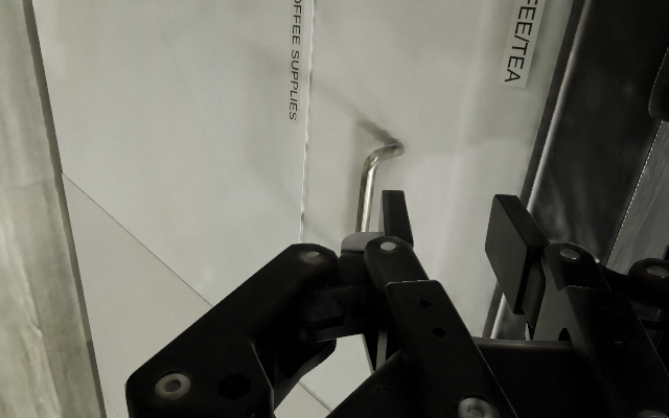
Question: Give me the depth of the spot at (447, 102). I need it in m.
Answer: 0.274 m.

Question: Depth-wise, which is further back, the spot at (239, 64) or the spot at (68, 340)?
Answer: The spot at (68, 340).

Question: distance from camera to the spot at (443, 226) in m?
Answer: 0.300 m.

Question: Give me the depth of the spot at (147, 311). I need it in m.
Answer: 0.702 m.

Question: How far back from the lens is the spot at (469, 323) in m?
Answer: 0.306 m.

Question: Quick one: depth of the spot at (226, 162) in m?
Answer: 0.450 m.

